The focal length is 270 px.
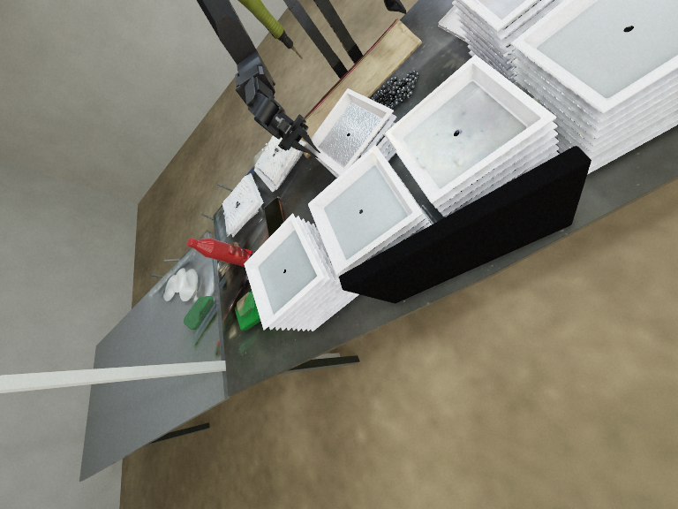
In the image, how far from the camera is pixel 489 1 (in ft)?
1.679

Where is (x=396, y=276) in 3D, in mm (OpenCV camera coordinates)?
(105, 39, 487)

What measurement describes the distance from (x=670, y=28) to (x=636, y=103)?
0.094 meters

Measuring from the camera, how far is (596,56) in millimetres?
387

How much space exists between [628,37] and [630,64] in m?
0.046

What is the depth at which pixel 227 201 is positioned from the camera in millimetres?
1146

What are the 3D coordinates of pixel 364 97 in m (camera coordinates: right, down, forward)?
(0.067, -0.420, 0.719)

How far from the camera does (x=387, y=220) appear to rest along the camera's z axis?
52.2 centimetres

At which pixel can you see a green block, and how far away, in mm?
(204, 307), 1174 mm

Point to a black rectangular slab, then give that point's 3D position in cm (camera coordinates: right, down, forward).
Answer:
(474, 246), at (23.1, -1.4, 45.8)

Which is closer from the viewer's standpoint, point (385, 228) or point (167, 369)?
point (385, 228)

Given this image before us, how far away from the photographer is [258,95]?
2.477ft

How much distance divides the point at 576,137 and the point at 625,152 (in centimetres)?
10.3

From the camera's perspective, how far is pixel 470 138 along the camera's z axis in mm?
466

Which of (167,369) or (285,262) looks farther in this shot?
(167,369)

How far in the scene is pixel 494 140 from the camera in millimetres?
441

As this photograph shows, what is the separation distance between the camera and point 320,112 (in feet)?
3.294

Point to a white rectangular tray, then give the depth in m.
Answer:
(354, 134), 0.734 m

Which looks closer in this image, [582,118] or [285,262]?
[582,118]

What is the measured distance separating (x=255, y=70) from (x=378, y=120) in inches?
17.95
